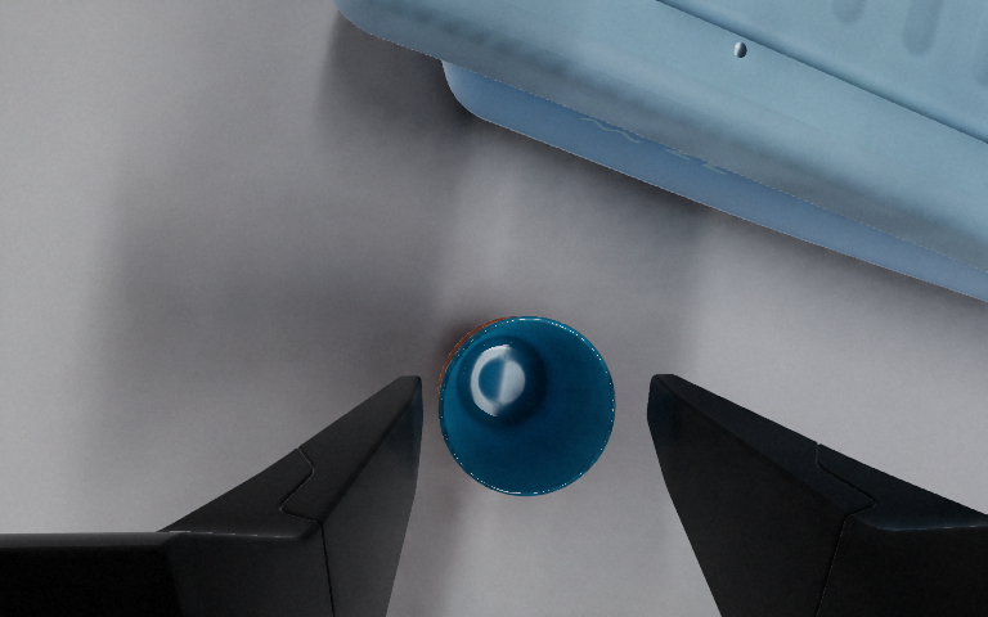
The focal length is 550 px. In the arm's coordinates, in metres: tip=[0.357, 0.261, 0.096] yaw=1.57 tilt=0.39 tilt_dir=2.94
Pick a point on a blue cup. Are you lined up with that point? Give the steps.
Blue cup: at (501, 379)
Spot straight below the gripper: (498, 369)
Error right in the image ≈ 0.001 m
Error up in the image ≈ -0.004 m
Image right, in the arm's axes = (cos(yaw), sin(yaw)) = (cos(1.57), sin(1.57)) = (0.001, 1.000)
Image up, in the arm's axes = (-sin(yaw), cos(yaw)) = (-1.000, 0.001)
Move = error right × image right + error up × image up = 0.001 × (0.001, 1.000) + (-0.004) × (-1.000, 0.001) = (0.004, 0.001) m
Goal = tip + move = (0.357, 0.261) + (0.004, 0.001) = (0.361, 0.262) m
Distance to move = √(0.004² + 0.001²) = 0.004 m
Lined up (within 0.02 m)? 0.004 < 0.02, so yes
